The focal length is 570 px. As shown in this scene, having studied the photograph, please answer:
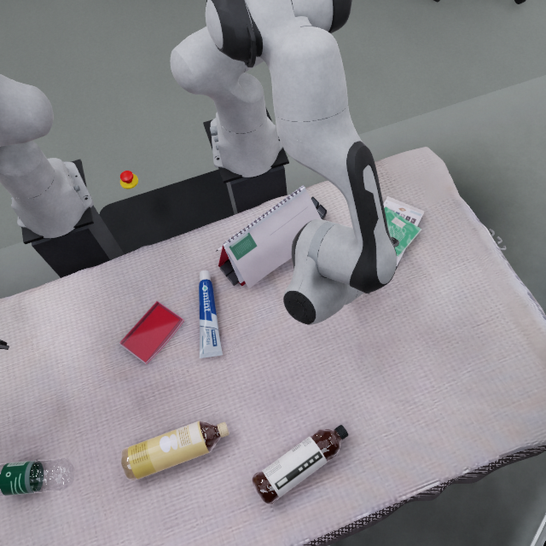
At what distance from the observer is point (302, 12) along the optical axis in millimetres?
801

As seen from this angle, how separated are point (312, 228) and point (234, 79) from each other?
38.1cm

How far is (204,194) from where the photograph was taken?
6.846 ft

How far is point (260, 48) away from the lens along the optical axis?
31.59 inches

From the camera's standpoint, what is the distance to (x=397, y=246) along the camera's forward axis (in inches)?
49.78

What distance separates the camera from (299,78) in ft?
2.550

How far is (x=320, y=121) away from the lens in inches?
31.85

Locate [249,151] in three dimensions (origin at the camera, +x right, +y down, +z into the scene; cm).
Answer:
(-5.5, -28.6, 134.3)

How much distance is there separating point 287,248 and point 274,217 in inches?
3.26

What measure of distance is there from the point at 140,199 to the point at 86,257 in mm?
665

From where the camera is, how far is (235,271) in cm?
122.3

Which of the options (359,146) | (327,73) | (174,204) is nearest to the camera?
(327,73)

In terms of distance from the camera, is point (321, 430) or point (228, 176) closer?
point (321, 430)

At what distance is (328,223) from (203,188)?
118.8cm

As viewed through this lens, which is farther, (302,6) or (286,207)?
(286,207)

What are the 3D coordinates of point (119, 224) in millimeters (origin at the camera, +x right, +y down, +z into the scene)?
(-551, -174, 2056)

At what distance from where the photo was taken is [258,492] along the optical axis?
102.2 cm
